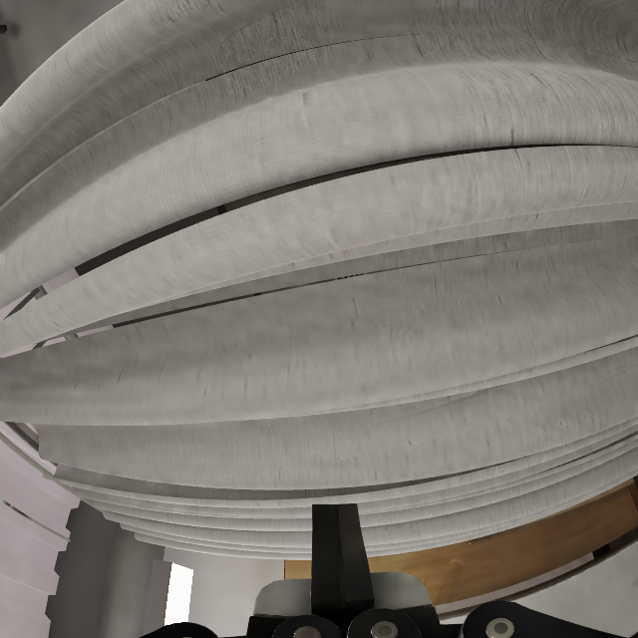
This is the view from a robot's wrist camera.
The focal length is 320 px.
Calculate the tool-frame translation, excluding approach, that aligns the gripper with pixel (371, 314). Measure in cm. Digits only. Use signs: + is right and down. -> (6.0, -4.7)
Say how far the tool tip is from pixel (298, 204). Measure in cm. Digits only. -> 15.7
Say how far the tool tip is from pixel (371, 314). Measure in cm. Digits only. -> 32.7
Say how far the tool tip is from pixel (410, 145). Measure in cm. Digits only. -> 18.3
